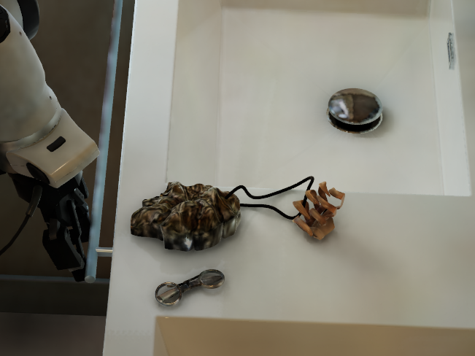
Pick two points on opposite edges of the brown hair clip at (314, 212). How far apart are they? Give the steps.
Physical size ≈ 5.2 cm
Edges: (303, 231), (328, 190)
Size in the image = √((328 − 303)² + (231 − 190)²) = 48 px
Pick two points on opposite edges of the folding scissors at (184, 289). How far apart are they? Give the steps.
Physical size ≈ 7.6 cm
Edges: (155, 298), (224, 277)
Size in the image = √((224 − 155)² + (298 − 277)²) = 72 px
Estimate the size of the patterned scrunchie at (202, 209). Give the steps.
Physical size ≈ 10.7 cm
Edges: (137, 210), (239, 223)
Size in the image = √((239 − 137)² + (223 − 210)²) = 103 px
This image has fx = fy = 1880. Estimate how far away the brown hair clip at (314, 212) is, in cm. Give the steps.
Distance = focal length × physical size / size in the image = 1880 × 5.2 / 48 = 203.7 cm
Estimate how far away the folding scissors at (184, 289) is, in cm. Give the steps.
Distance = focal length × physical size / size in the image = 1880 × 7.6 / 72 = 198.4 cm
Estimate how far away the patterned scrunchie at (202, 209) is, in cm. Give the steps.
Distance = focal length × physical size / size in the image = 1880 × 10.7 / 103 = 195.3 cm
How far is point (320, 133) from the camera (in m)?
2.282
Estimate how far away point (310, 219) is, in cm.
197.0
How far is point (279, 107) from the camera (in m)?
2.312
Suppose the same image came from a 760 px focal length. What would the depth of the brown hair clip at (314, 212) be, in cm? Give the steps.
Distance = focal length × physical size / size in the image = 760 × 5.2 / 48 = 82.3 cm
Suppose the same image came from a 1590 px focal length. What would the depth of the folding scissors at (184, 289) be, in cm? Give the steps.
Distance = focal length × physical size / size in the image = 1590 × 7.6 / 72 = 167.8 cm
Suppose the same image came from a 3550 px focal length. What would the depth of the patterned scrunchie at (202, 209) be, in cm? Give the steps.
Distance = focal length × physical size / size in the image = 3550 × 10.7 / 103 = 368.8 cm
